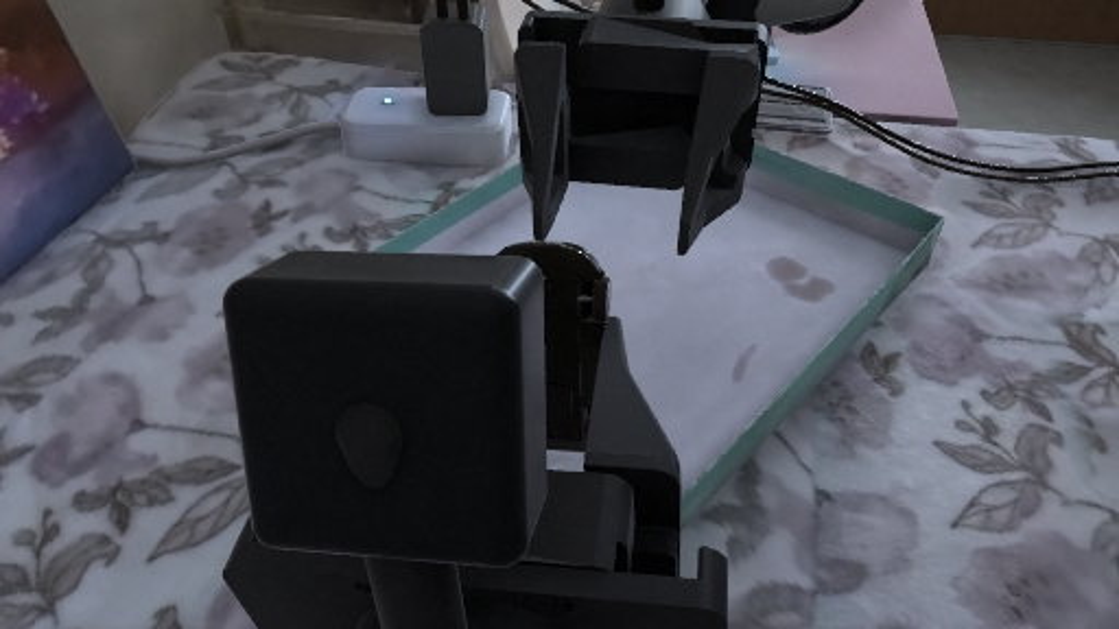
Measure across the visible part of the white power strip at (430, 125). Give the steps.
Real size ≈ 12.2 cm
Endpoints: (339, 123), (511, 128)
Apparent size = √((511 − 339)² + (128 − 123)²) = 172 px
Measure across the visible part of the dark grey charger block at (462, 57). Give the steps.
Real size ≈ 4.6 cm
Endpoints: (422, 59), (489, 56)
Apparent size = √((489 − 422)² + (59 − 56)²) = 67 px
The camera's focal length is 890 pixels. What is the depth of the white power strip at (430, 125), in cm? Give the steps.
Distance = focal length × real size / apparent size = 890 × 12.2 / 172 = 63.1 cm
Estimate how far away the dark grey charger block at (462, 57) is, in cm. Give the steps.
Distance = focal length × real size / apparent size = 890 × 4.6 / 67 = 61.1 cm
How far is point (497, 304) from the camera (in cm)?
11.3
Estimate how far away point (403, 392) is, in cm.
11.8
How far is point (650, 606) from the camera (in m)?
0.165
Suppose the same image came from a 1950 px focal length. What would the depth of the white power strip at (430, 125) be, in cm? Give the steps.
Distance = focal length × real size / apparent size = 1950 × 12.2 / 172 = 138.3 cm
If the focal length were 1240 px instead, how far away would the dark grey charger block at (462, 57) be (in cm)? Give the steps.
Distance = focal length × real size / apparent size = 1240 × 4.6 / 67 = 85.1 cm
